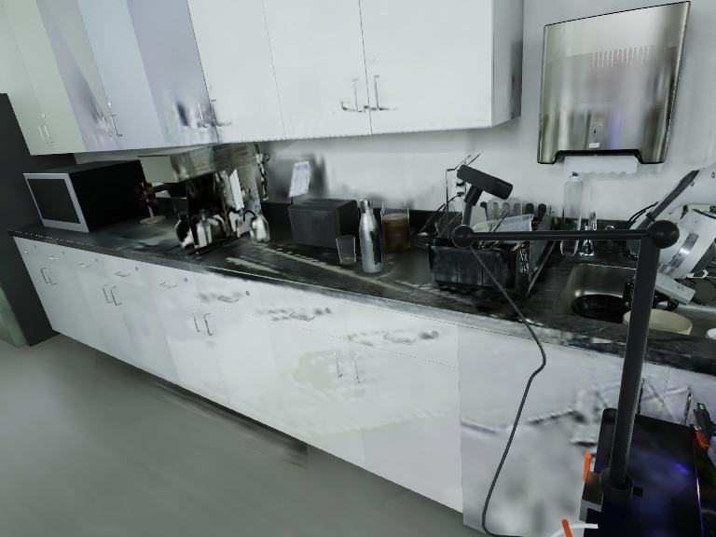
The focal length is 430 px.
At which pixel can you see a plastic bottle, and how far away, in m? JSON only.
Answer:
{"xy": [570, 201], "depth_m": 1.394}

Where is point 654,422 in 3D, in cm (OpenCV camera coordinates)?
(62.2, 32.4, 90.6)

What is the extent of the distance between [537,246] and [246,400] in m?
1.48

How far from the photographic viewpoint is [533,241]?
120.8cm

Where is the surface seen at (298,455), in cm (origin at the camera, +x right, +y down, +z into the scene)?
(-26.2, 82.8, 190.8)

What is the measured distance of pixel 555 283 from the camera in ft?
4.20

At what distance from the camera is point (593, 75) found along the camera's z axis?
115.3cm

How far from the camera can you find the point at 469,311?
118.1 centimetres

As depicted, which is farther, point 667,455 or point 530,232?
point 667,455

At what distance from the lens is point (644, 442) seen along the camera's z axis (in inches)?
33.91

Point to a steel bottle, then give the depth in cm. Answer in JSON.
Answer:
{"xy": [371, 249], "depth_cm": 148.0}

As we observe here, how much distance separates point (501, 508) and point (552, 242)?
904mm

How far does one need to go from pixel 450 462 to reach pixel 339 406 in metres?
0.45

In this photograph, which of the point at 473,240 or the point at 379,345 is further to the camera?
the point at 379,345

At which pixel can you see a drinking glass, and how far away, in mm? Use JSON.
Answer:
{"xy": [346, 255], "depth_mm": 1604}

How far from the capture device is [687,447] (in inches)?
33.05

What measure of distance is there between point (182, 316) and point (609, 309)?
1.80 m

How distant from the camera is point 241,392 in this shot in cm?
203.5

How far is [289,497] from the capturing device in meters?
1.71
